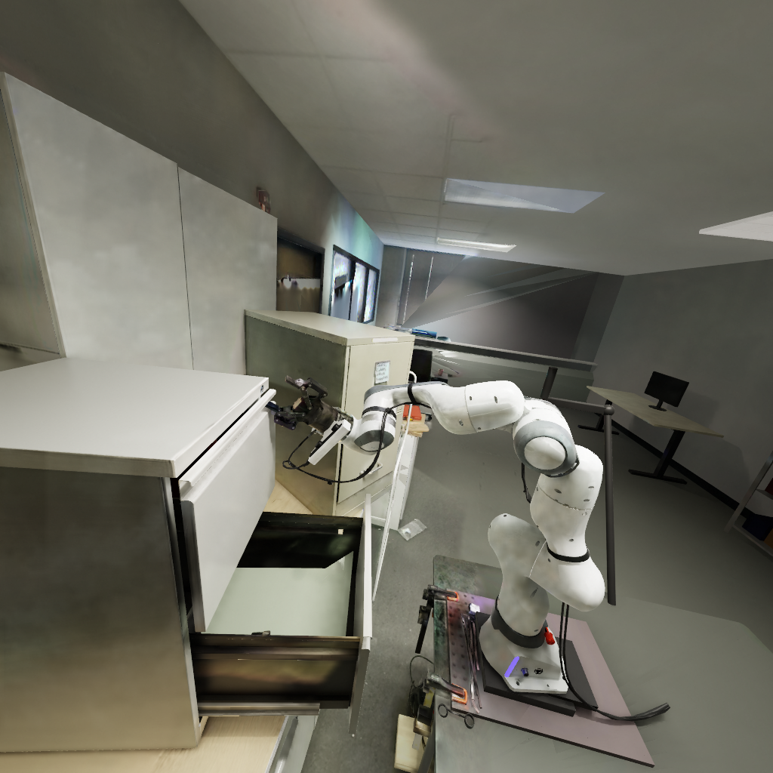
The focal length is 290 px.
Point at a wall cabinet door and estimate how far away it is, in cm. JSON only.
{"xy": [80, 215], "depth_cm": 66.7}
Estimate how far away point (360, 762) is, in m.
1.160
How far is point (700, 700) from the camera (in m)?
0.781
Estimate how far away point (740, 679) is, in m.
0.844
